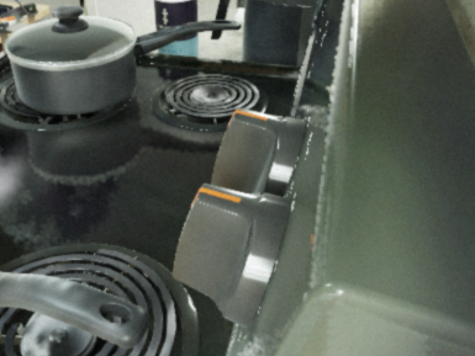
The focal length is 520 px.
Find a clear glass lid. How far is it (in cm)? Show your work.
Pixel: (99, 33)
Edges: (7, 37), (136, 37)
Size in the image = 136 - 7 = 129 px
Actual size: about 19.2 cm
Depth = focal length * actual size / size in the image = 520 * 19.2 / 129 = 77.4 cm
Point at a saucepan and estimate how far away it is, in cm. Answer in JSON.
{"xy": [86, 91], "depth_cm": 72.7}
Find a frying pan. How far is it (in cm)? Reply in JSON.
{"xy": [73, 306], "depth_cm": 33.9}
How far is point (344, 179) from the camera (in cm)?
14.3
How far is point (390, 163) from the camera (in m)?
0.152
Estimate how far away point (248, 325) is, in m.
0.198
